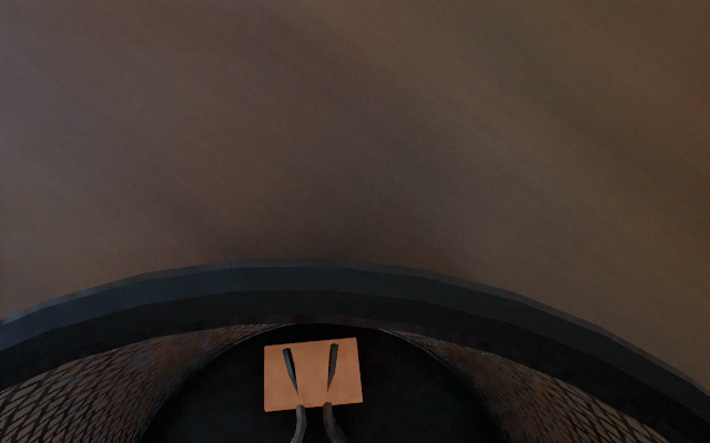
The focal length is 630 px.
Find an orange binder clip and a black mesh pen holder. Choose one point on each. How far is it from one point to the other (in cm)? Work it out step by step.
Orange binder clip: pixel (321, 385), depth ≈ 12.4 cm
Black mesh pen holder: pixel (209, 411), depth ≈ 13.1 cm
Gap across the image ≈ 2.4 cm
Depth gap = 13.1 - 12.4 = 0.7 cm
Straight-line distance = √(gap across the image² + depth gap²) = √(2.4² + 0.7²) = 2.5 cm
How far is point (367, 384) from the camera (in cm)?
13.2
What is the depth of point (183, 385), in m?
0.130
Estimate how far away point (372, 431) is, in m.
0.131
